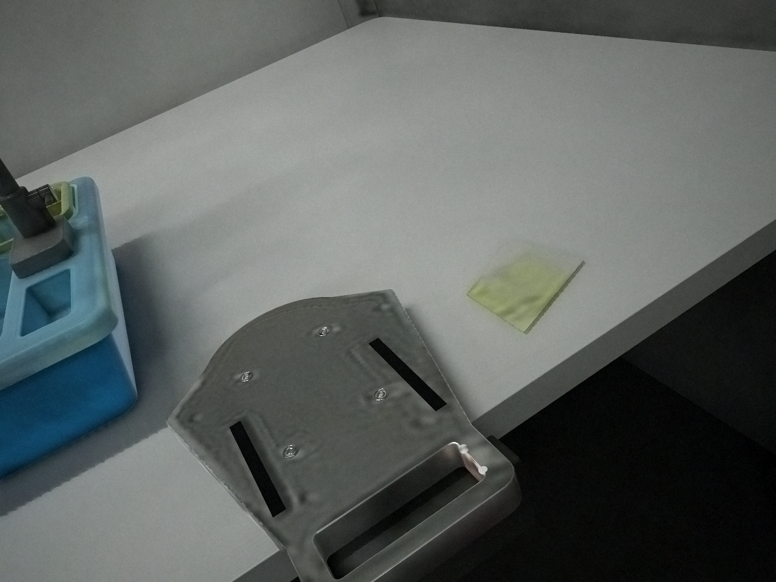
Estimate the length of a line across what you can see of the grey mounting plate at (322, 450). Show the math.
Actual size ≈ 14.0 cm
Opposite edges: (256, 524), (446, 381)
Size in the image = √((446 − 256)² + (524 − 381)²) = 238 px
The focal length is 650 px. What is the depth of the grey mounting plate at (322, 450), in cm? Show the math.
Distance = focal length × actual size / size in the image = 650 × 14.0 / 238 = 38.2 cm
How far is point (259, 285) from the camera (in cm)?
63.6
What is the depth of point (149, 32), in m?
1.32
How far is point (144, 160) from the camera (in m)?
1.13
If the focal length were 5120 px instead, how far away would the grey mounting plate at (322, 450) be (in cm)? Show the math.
Distance = focal length × actual size / size in the image = 5120 × 14.0 / 238 = 301.2 cm
